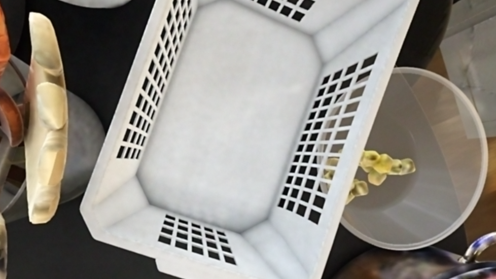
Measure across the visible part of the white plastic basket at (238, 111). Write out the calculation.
Real size ≈ 18.9 cm
Edge pixels: (136, 53), (367, 138)
Size in the image = √((367 − 136)² + (138 − 53)²) = 246 px
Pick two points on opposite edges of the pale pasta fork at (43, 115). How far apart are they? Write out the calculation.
Real size ≈ 4.6 cm
Edge pixels: (34, 12), (52, 216)
Size in the image = √((52 − 34)² + (216 − 12)²) = 205 px
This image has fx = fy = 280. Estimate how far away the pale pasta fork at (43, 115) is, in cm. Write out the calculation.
Depth = focal length × real size ÷ size in the image = 280 × 4.6 ÷ 205 = 6.3 cm
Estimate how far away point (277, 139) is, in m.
0.320
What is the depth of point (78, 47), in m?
0.302
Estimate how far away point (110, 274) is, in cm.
31.1
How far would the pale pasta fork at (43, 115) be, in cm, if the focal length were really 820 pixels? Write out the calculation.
Depth = focal length × real size ÷ size in the image = 820 × 4.6 ÷ 205 = 18.4 cm
